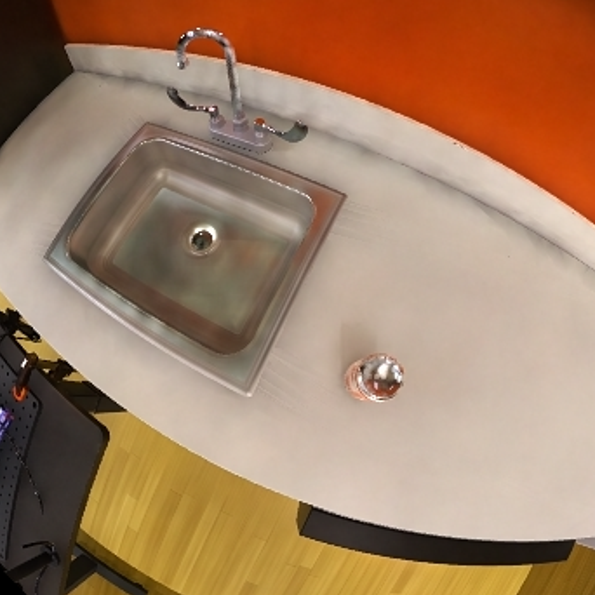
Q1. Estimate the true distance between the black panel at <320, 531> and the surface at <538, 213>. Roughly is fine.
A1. 68 centimeters.

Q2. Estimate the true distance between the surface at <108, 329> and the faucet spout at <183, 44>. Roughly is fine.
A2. 46 centimeters.

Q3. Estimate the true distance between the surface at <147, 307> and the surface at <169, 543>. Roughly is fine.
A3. 123 centimeters.

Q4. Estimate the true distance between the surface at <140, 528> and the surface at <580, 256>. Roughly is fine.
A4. 186 centimeters.

